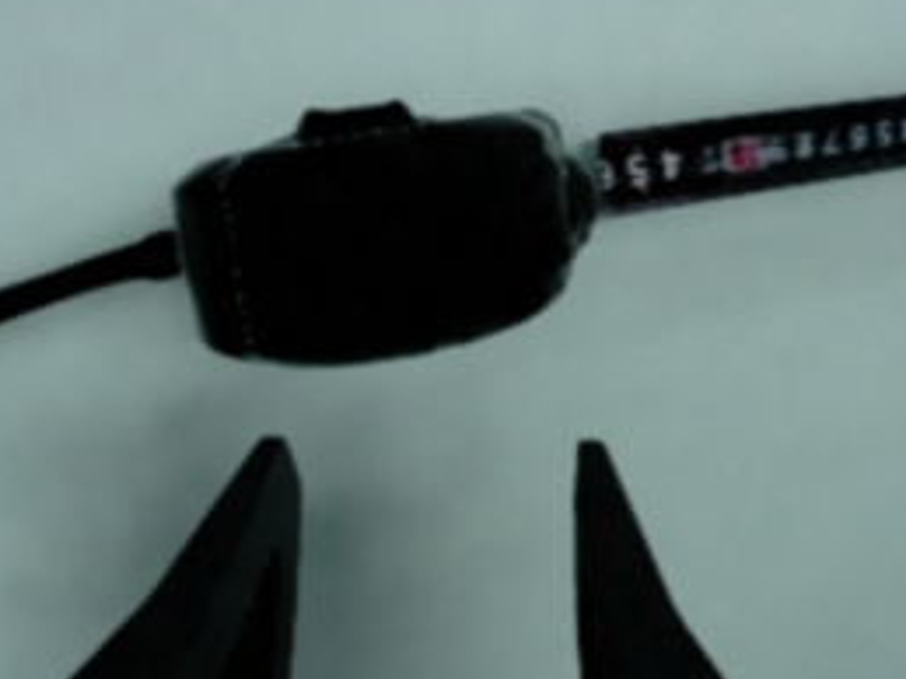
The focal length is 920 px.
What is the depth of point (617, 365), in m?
0.26
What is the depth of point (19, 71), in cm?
21.1
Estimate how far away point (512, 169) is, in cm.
16.9
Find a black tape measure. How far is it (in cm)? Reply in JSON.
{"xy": [316, 246], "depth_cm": 15.5}
